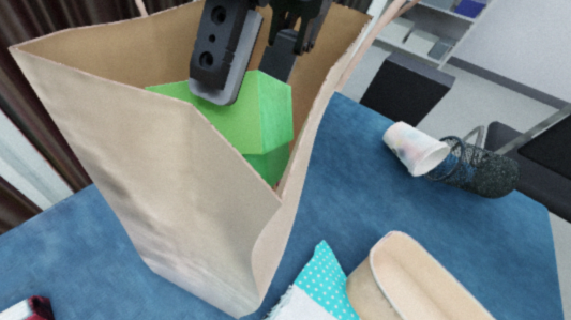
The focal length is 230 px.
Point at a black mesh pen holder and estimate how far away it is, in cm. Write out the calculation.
Position in the image: (511, 176)
Edge pixels: (467, 190), (483, 148)
Apparent size = √((483 − 467)² + (190 − 148)²) = 45 px
Physical size ≈ 7.4 cm
Depth = focal length × physical size / apparent size = 230 × 7.4 / 45 = 37.8 cm
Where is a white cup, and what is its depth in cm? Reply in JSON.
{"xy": [429, 164], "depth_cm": 43.7}
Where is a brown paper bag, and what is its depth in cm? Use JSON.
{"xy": [122, 140], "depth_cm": 8.7}
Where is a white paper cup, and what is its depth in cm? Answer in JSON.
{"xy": [403, 140], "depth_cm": 42.5}
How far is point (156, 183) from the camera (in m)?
0.104
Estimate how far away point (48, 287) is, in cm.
24.5
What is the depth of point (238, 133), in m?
0.101
